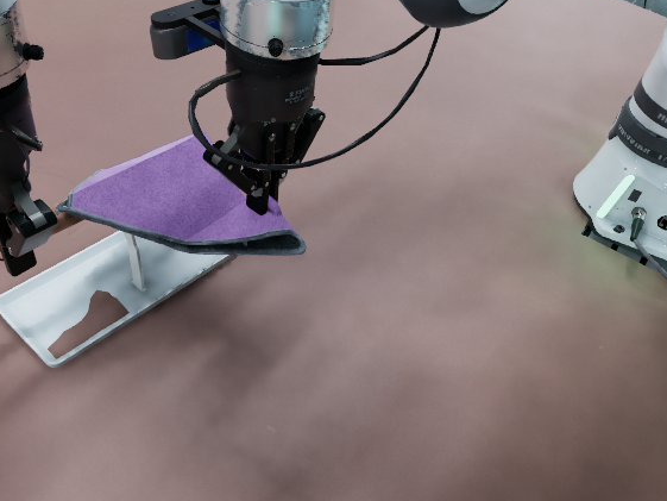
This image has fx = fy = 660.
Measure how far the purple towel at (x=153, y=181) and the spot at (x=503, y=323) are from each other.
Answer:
Best guess: 40.9 centimeters.
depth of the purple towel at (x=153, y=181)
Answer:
Somewhere near 62.8 centimeters.
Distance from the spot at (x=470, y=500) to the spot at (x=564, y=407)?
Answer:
About 15.5 centimeters apart.
